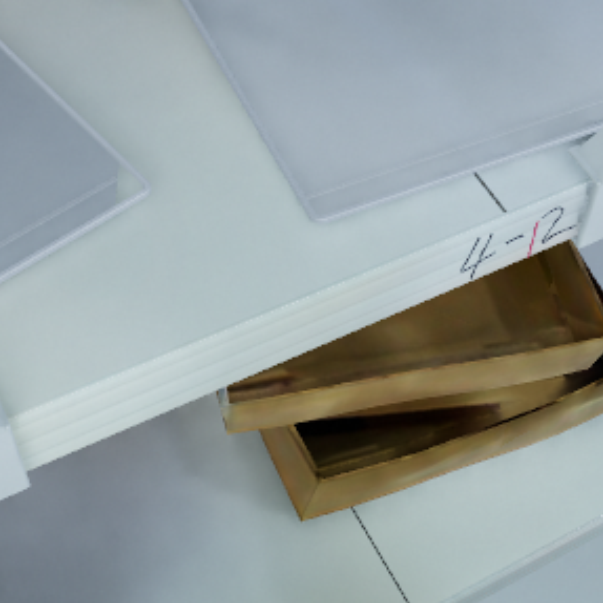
The z-distance from the camera to the light grey panel seen at x=417, y=55 is 30 inches.
By my estimate, point x=576, y=351 is 45 inches from the camera.
The camera is separated from point x=80, y=167 by 27 inches.
The z-distance from the camera to point x=32, y=320 is 25 inches.
In the depth comparison of point x=494, y=456 and point x=53, y=343, the closer one is point x=53, y=343.
The range from the camera to point x=1, y=372 is 24 inches.
